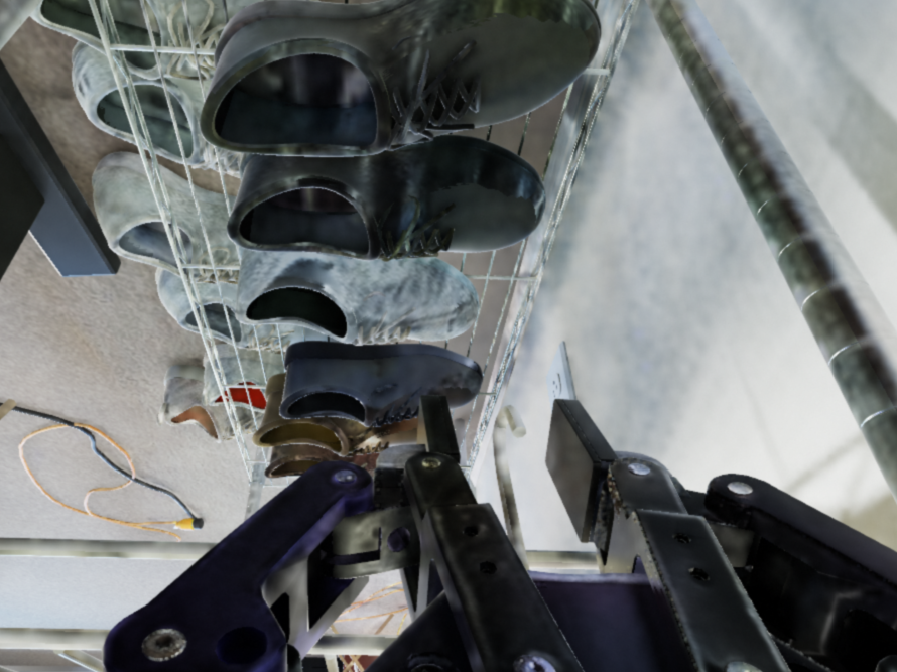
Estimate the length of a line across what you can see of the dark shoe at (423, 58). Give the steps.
Physical size ~ 26.8 cm
Edges: (205, 97), (600, 28)
Apparent size = sqrt((600 - 205)**2 + (97 - 28)**2) = 401 px
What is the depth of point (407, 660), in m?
0.081
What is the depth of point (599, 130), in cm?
57.1
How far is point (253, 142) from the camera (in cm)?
42.6
